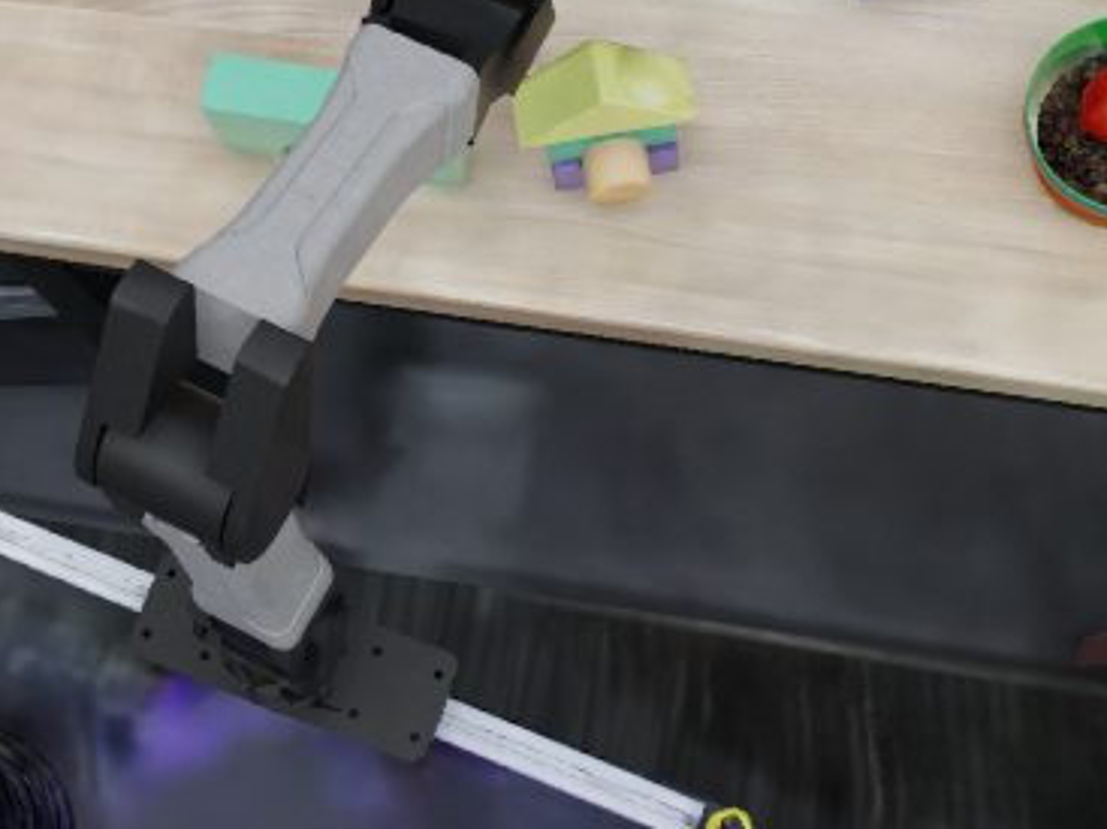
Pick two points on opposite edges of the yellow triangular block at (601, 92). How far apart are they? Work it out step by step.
Physical span ≈ 5.6 cm
Edge pixels: (593, 39), (608, 132)
Apparent span = √((608 − 593)² + (132 − 39)²) = 94 px
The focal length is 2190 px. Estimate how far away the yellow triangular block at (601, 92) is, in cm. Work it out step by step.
Depth = focal length × physical span / apparent span = 2190 × 5.6 / 94 = 130.5 cm
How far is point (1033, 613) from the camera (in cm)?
219.1
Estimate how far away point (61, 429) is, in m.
2.39
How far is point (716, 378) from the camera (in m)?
2.30
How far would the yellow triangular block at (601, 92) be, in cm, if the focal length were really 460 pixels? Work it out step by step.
Depth = focal length × physical span / apparent span = 460 × 5.6 / 94 = 27.4 cm
